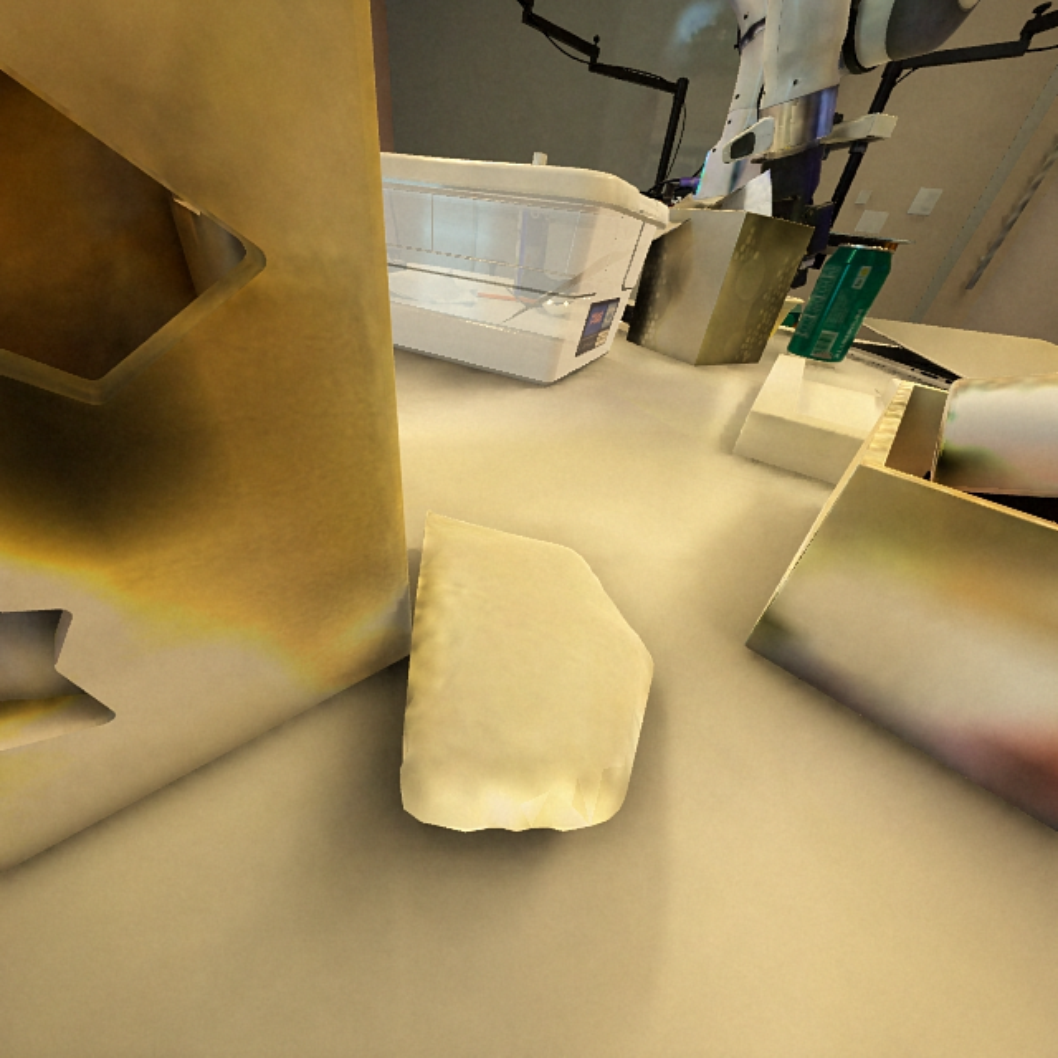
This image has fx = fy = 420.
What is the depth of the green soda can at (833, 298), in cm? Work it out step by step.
Actual size ≈ 6.6 cm
Edge pixels: (813, 288), (865, 315)
Size in the image = √((865 - 813)² + (315 - 288)²) = 59 px
Distance from the camera = focal length × actual size / size in the image = 420 × 6.6 / 59 = 47.0 cm
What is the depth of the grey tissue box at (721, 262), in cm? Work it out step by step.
Actual size ≈ 19.7 cm
Edge pixels: (685, 361), (754, 178)
Size in the image = √((754 - 685)² + (361 - 178)²) = 196 px
Distance from the camera = focal length × actual size / size in the image = 420 × 19.7 / 196 = 42.2 cm
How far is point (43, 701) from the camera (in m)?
0.067
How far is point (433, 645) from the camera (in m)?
0.079
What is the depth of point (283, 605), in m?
0.079
